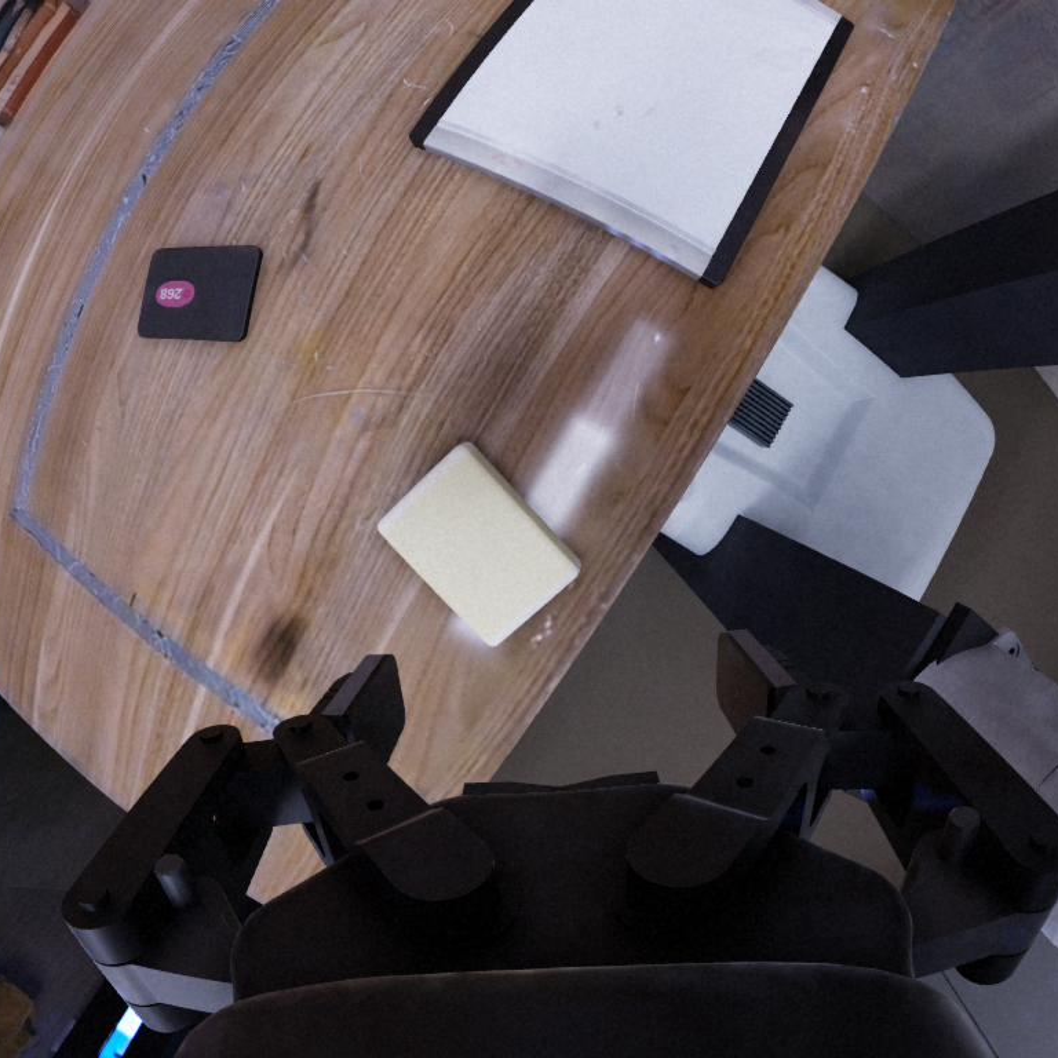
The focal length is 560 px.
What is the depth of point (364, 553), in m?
0.34
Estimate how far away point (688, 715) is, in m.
1.31
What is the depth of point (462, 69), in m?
0.27
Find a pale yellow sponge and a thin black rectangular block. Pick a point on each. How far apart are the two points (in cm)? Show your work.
Pale yellow sponge: at (493, 584), depth ≈ 32.6 cm
Thin black rectangular block: at (207, 294), depth ≈ 30.0 cm
Gap across the image ≈ 27.1 cm
Depth gap = 32.6 - 30.0 = 2.6 cm
Straight-line distance = √(gap across the image² + depth gap²) = √(27.1² + 2.6²) = 27.2 cm
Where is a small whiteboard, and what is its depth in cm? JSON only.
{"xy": [595, 87], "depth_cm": 27.8}
